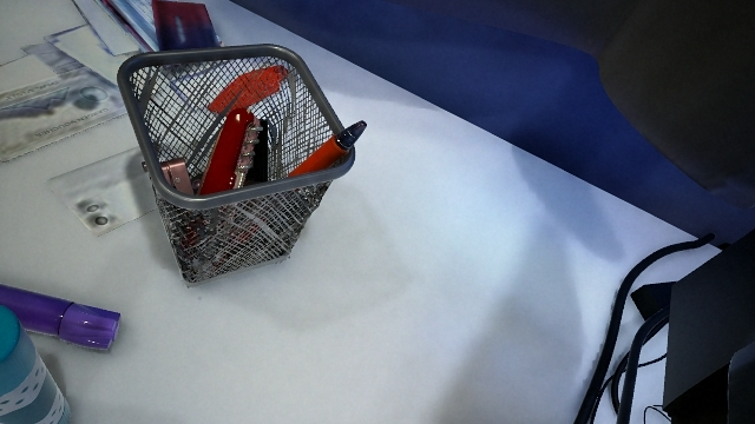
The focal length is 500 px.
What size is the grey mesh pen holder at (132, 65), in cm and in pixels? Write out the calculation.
Physical size: about 13.5 cm
Opposite edges: (214, 47), (282, 261)
Size in pixels = sqrt((282 - 214)^2 + (261 - 47)^2) = 225 px
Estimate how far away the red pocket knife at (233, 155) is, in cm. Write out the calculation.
Physical size: about 2.3 cm
Opposite edges: (212, 148), (249, 161)
Size in pixels = sqrt((249 - 212)^2 + (161 - 148)^2) = 39 px
Distance = focal length * physical size / size in pixels = 500 * 2.3 / 39 = 29.5 cm
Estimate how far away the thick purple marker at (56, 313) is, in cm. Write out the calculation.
Physical size: about 1.9 cm
Opposite edges: (51, 335), (61, 298)
Size in pixels = sqrt((61 - 51)^2 + (335 - 298)^2) = 38 px
Distance = focal length * physical size / size in pixels = 500 * 1.9 / 38 = 25.0 cm
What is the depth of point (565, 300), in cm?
38.8
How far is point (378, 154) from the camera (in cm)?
42.2
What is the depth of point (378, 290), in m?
0.343
